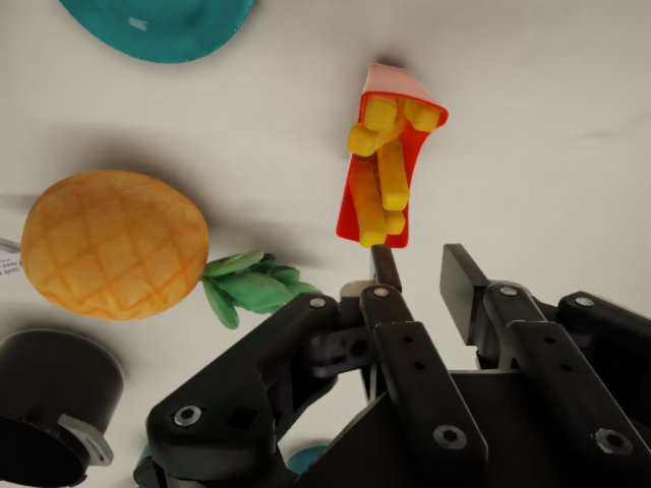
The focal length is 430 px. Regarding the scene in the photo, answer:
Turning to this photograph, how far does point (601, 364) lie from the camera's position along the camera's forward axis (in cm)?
12.2

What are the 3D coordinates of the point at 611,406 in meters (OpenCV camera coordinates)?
(0.050, 0.028, 0.076)

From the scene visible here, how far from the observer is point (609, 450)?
2.63 inches

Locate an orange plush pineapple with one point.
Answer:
[137, 249]

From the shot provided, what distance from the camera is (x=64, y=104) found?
0.246 m

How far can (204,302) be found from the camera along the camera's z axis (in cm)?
34.2

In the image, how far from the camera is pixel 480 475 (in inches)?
2.60

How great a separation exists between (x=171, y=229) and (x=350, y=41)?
0.450 feet

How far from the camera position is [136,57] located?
0.220 meters

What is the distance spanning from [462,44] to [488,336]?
0.534 ft

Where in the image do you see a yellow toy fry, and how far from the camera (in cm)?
[391,200], 20.3 cm

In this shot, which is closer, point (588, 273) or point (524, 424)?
point (524, 424)

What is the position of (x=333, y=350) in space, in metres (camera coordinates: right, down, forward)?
(0.002, 0.029, 0.118)

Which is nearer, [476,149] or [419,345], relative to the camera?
[419,345]

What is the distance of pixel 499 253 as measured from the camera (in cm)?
30.5

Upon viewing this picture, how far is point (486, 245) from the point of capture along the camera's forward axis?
0.301 metres

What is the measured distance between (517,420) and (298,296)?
0.062 m

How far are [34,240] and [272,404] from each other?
177mm

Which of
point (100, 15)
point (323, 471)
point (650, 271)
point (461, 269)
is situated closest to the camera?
point (323, 471)
